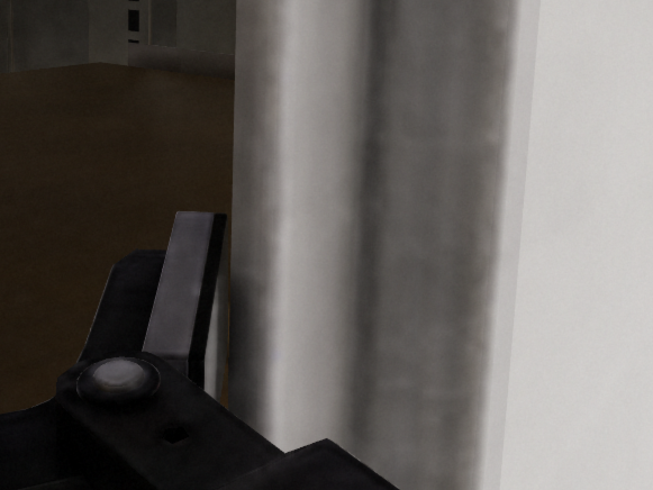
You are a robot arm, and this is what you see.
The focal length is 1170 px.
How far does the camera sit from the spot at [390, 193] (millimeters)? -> ~146 millimetres
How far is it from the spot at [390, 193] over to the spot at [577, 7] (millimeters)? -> ~34 millimetres
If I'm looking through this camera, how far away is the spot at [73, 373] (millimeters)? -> ~110 millimetres
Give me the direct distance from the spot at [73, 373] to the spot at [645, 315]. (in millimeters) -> ~126 millimetres
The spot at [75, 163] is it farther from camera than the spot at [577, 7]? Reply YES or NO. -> YES
